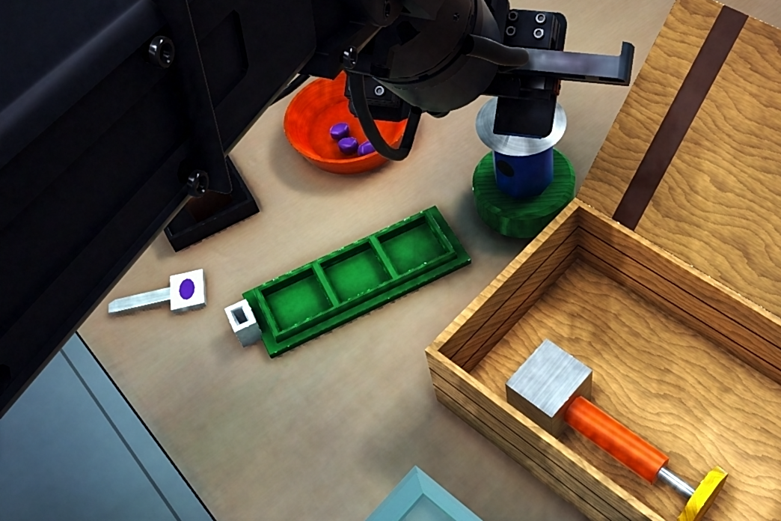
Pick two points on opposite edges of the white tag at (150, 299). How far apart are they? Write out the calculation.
True span ≈ 6.5 cm
Edges: (108, 309), (205, 287)
Span in pixels = sqrt((205 - 108)^2 + (309 - 287)^2) = 99 px
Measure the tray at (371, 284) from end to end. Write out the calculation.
True span ≈ 15.7 cm
Edges: (236, 336), (453, 232)
Span in pixels = sqrt((453 - 236)^2 + (336 - 232)^2) = 241 px
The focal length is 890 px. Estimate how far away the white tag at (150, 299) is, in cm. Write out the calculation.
Depth = focal length * true span / span in pixels = 890 * 6.5 / 99 = 58.4 cm
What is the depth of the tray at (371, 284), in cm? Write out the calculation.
Depth = focal length * true span / span in pixels = 890 * 15.7 / 241 = 58.0 cm
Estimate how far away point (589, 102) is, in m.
0.678
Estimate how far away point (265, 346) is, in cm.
56.5
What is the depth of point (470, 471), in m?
0.512
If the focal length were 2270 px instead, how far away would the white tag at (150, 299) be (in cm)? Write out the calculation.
Depth = focal length * true span / span in pixels = 2270 * 6.5 / 99 = 149.0 cm
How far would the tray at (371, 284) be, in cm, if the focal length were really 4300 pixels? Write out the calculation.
Depth = focal length * true span / span in pixels = 4300 * 15.7 / 241 = 280.1 cm
